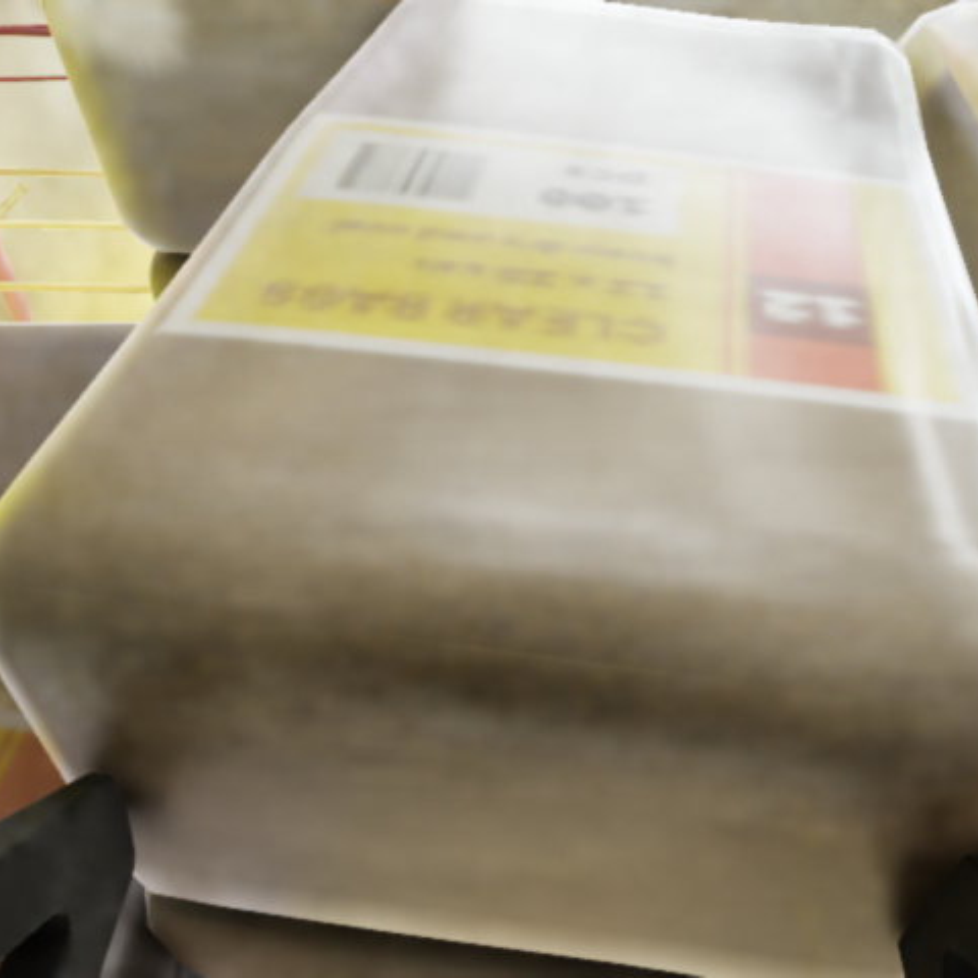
How much should the claw move across and up or down to aim at the spot at pixel [111, 19] (cm)?
Answer:
Pointing the fingers straight at the spot at pixel [111, 19] calls for a shift of 9.7 centimeters to the left and 8.8 centimeters up.
The spot at pixel [400, 333], left of the hand or right of it?
Answer:
The spot at pixel [400, 333] lies to the gripper's left.
to reach the spot at pixel [15, 422] the gripper should move how much each direction in its frame
Give it in cm.
Answer:
To land the fingertips on the spot at pixel [15, 422], translate the gripper 11.4 centimeters to the left, 0.7 centimeters up and 11.3 centimeters forward.
In the wrist cam, what up/down offset separates the end effector's pointing axis from the spot at pixel [400, 333] (cm)?
Answer:
The up/down offset of the spot at pixel [400, 333] from the tool axis, in the end effector's frame, is 5.1 centimeters up.
